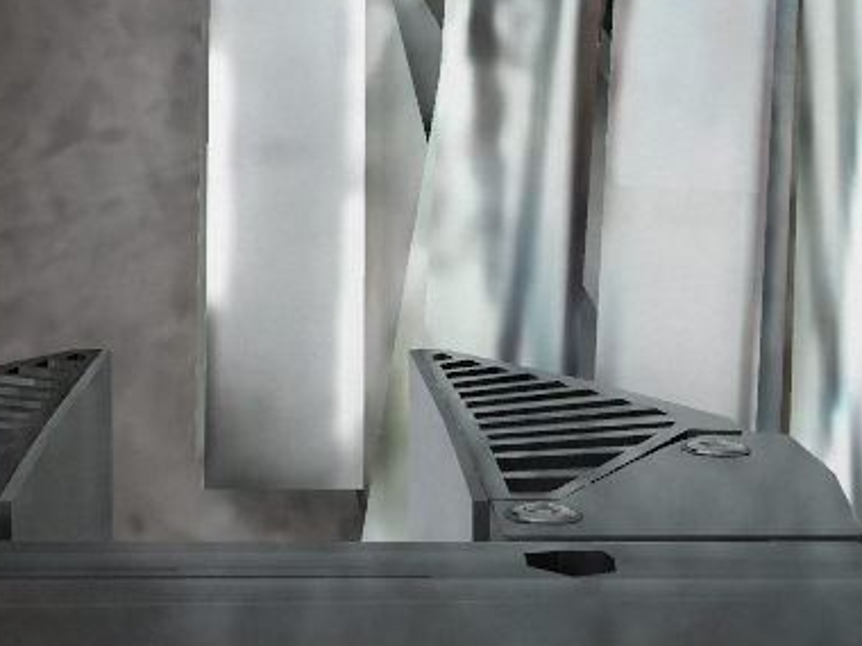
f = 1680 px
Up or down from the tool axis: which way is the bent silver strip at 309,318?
It's up.
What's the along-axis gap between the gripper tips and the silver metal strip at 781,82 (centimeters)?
1.1 centimeters along the approach axis.
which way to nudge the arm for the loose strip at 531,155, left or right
Looks like right.
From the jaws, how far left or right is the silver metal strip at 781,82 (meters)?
Estimate: 0.060 meters to the right.
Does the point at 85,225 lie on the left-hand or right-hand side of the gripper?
I'm going with left.
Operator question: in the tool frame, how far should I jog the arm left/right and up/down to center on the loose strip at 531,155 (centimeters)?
It's 3.2 centimeters to the right and 3.4 centimeters up in the gripper's frame.
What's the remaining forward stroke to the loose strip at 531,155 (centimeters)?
Roughly 1.6 centimeters.
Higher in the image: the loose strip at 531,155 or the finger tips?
The loose strip at 531,155 is higher in the image.
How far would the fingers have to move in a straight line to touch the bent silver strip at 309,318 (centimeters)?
roughly 2.0 centimeters
